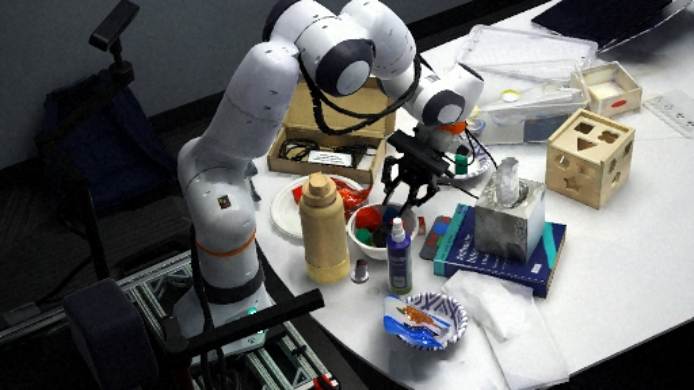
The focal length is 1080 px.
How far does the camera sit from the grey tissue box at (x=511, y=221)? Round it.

7 feet

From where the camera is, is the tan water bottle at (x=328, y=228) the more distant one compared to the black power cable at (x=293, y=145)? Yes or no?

no

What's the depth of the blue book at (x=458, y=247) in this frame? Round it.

7 feet

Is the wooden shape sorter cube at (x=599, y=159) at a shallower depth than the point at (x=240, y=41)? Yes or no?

yes

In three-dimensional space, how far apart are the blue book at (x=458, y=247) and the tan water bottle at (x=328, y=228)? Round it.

1 foot

